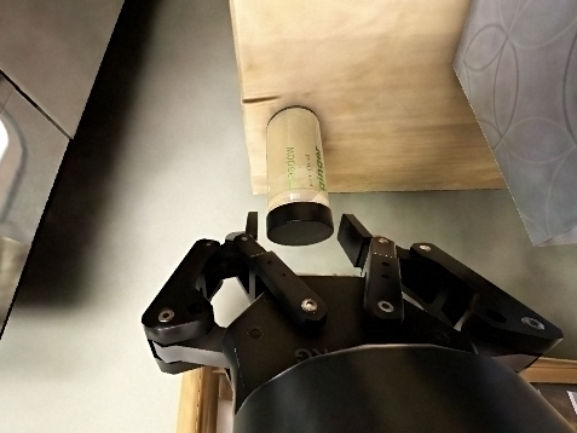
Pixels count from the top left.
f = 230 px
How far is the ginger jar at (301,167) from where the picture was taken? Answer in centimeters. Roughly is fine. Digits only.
17

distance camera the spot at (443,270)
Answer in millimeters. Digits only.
115

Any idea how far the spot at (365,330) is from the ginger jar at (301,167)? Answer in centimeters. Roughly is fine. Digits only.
12

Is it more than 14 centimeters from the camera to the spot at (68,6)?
Yes.

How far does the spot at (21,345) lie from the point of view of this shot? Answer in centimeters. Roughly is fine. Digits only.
19

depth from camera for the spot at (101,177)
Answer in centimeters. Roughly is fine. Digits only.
31

